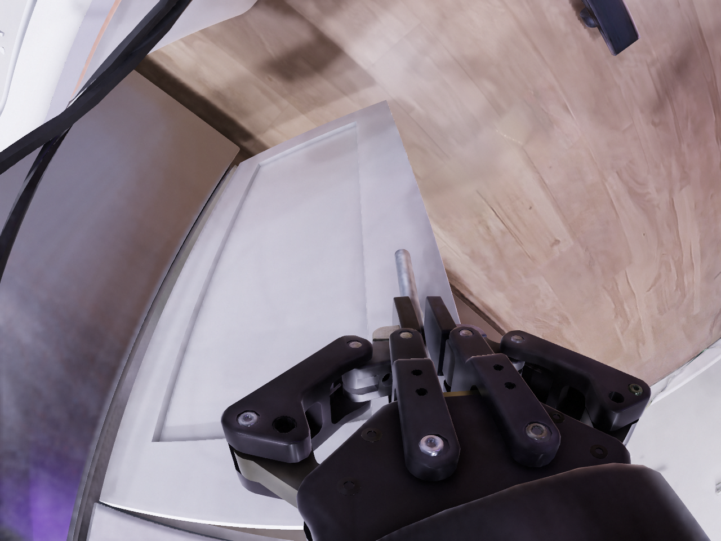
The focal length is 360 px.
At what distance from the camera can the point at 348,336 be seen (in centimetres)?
12.4

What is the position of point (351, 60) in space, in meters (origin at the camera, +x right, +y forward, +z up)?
(-0.018, 0.611, 0.407)

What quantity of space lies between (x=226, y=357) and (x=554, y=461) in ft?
0.821

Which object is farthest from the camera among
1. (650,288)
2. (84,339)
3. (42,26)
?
(650,288)

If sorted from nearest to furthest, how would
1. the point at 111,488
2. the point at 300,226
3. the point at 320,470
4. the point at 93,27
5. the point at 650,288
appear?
1. the point at 320,470
2. the point at 93,27
3. the point at 111,488
4. the point at 300,226
5. the point at 650,288

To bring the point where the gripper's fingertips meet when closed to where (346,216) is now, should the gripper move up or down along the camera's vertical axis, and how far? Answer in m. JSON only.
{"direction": "up", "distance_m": 0.075}

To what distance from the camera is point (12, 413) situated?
0.167 metres

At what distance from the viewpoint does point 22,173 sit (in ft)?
0.854

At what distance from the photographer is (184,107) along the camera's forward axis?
0.561 metres

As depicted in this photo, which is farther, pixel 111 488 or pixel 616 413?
pixel 111 488

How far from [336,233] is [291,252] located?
0.047 m

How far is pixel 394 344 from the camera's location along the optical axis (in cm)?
11.8

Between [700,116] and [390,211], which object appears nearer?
[390,211]

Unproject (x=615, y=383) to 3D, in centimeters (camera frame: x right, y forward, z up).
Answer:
(7.9, 8.7, -3.5)

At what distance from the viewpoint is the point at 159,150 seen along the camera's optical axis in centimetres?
45.9

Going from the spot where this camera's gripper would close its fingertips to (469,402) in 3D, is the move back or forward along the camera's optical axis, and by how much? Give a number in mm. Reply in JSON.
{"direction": "back", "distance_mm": 80}

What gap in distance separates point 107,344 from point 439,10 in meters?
0.733

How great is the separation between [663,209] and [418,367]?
1.208 m

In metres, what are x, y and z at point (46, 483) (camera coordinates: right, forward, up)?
(-0.239, 0.161, -0.162)

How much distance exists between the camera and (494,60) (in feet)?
1.973

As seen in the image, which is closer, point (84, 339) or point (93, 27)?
point (93, 27)

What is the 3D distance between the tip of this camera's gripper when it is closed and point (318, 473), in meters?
0.110

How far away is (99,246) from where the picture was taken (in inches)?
12.32

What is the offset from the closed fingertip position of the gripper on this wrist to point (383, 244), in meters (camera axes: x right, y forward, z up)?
(-0.008, 0.104, 0.043)

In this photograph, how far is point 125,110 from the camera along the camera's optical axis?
43.7 cm

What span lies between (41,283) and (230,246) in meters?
0.219

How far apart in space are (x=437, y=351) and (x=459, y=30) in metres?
0.674
